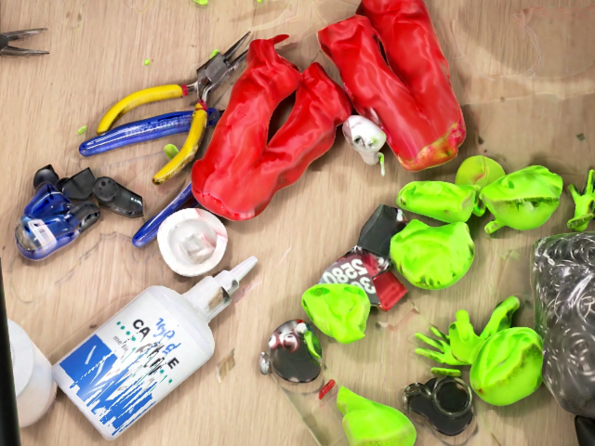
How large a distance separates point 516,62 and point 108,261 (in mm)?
311

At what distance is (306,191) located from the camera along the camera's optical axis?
3.231 ft

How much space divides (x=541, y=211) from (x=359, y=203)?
0.395 ft

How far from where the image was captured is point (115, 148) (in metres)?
0.979

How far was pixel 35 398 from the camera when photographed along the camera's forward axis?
0.876 meters

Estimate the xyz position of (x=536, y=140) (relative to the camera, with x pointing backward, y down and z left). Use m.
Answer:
(-1.002, -0.056, -0.163)

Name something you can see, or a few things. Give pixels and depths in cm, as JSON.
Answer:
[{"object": "white glue bottle", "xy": [106, 371], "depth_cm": 90.9}, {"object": "blue handled cutters", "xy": [184, 121], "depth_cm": 97.9}]

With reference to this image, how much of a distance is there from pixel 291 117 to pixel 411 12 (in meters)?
0.108

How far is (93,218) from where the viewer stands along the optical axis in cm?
95.6

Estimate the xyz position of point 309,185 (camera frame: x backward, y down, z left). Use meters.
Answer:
(-0.986, -0.025, -0.008)

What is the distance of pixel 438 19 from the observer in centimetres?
102.1

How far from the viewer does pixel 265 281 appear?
0.968 meters

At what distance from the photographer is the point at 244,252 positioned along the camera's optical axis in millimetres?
972

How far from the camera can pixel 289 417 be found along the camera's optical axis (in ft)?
3.106

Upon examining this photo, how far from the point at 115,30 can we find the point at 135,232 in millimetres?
144
